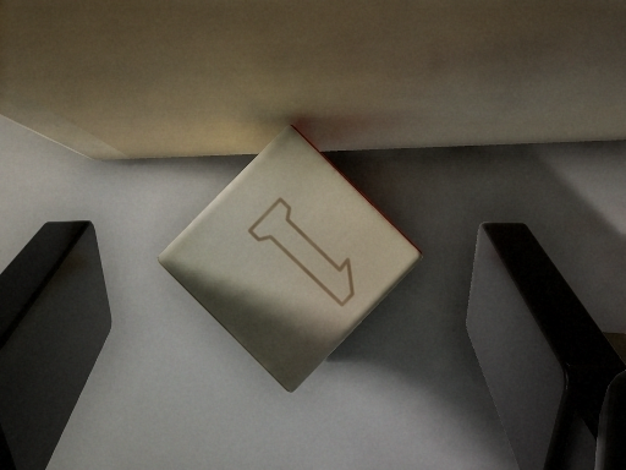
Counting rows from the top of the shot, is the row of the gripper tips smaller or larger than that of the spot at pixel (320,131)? Larger.
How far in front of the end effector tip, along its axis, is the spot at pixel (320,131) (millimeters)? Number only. 9
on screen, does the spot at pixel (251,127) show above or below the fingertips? Above.
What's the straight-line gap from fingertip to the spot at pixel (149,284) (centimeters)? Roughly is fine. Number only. 3
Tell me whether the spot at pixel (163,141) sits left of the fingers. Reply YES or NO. YES.
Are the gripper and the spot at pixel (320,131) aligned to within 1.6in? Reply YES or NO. YES.
